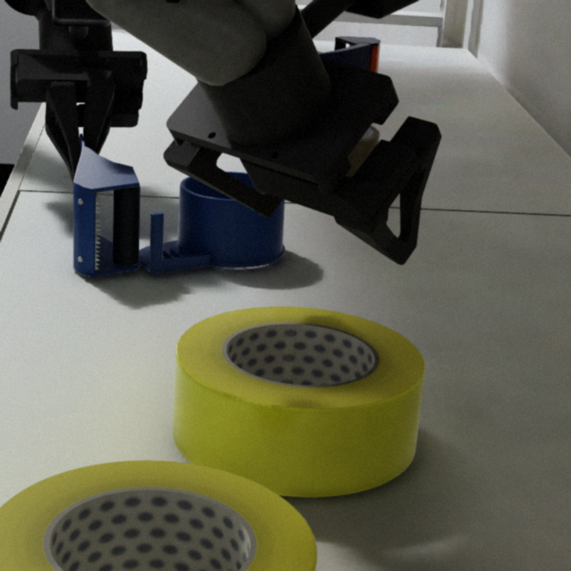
sensor-to-blue tape dispenser at (x=259, y=236) distance: 92.6cm
pixel (x=239, y=423) distance from viewpoint: 63.8cm
pixel (x=136, y=110) vs pixel (x=162, y=311) farther: pixel (x=136, y=110)
distance from camera to pixel (x=187, y=433): 66.5cm
sensor-to-pixel (x=488, y=563) distance: 60.1cm
pixel (x=178, y=488) observed depth: 55.0cm
viewer distance to pixel (x=200, y=4): 58.6cm
